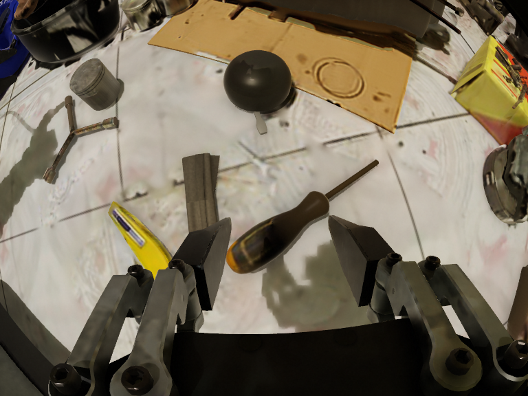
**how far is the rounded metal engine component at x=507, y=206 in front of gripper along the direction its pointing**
8.7cm.

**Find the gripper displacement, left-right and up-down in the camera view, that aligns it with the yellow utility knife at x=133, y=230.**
Left: 14.9cm, then down: 5.2cm.

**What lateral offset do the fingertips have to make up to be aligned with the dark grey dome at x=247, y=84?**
Left: 2.9cm.

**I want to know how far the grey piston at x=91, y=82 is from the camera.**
23.8cm.

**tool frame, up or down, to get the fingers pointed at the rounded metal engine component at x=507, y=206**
Down.

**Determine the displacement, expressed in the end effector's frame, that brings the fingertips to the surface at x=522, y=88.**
Right: 35.2cm, then up: 14.1cm, then forward: 11.4cm.

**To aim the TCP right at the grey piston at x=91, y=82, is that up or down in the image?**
Up.

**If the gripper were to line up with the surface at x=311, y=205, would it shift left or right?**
Right.

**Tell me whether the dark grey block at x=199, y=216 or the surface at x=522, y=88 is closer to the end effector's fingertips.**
The dark grey block at x=199, y=216.

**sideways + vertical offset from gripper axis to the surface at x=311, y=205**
Right: 3.3cm, then down: 2.2cm.

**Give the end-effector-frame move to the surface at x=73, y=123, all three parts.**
Left: 28.4cm, then up: 7.1cm, then forward: 16.4cm.

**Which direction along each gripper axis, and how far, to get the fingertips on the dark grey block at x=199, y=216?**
Left: 7.4cm, then down: 3.7cm, then forward: 9.8cm.

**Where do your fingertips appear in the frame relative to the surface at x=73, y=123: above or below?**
Below.

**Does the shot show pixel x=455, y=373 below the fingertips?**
Yes.

